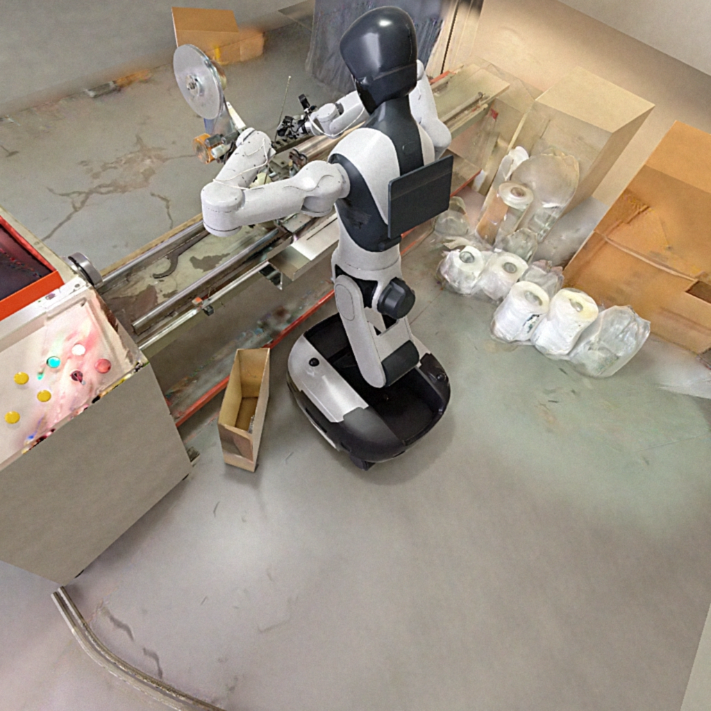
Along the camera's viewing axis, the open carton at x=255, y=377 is 2.19 m out.
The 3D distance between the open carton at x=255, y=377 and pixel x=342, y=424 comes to 0.49 m.
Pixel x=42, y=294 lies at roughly 1.18 m from the camera.
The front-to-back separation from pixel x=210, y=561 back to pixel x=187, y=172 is 1.20 m.
